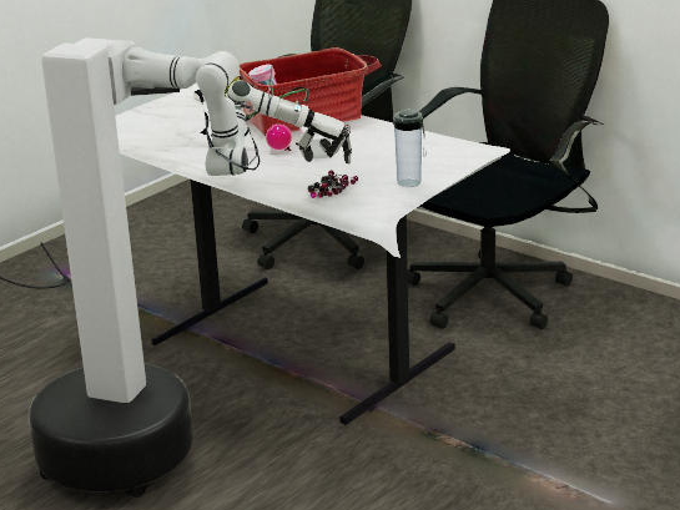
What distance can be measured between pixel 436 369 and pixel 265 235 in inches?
47.79

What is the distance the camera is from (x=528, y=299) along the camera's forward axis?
15.248 ft

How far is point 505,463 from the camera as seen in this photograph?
3.959m

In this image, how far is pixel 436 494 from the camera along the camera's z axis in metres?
3.838

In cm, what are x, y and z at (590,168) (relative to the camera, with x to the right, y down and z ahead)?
(86.6, -29.7, 485.2)

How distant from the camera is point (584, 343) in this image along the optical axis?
4.553 m

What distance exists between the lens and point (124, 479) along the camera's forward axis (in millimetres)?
3793

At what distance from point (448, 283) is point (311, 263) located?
0.529 m

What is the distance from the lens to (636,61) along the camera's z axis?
458.3 centimetres

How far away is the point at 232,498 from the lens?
3.859 m

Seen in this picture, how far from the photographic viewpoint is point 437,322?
15.269ft

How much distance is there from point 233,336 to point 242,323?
0.291 feet

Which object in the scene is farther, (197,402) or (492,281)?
(492,281)

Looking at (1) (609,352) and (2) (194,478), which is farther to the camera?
(1) (609,352)

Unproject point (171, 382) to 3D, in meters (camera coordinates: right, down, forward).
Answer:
(-0.480, 0.363, 4.003)

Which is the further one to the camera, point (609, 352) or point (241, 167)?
point (609, 352)

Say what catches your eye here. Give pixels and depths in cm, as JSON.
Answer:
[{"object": "chair", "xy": [523, 59], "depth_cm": 477.4}, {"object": "clear plastic bottle", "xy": [406, 147], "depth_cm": 386.3}]

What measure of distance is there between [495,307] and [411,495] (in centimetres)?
112.7
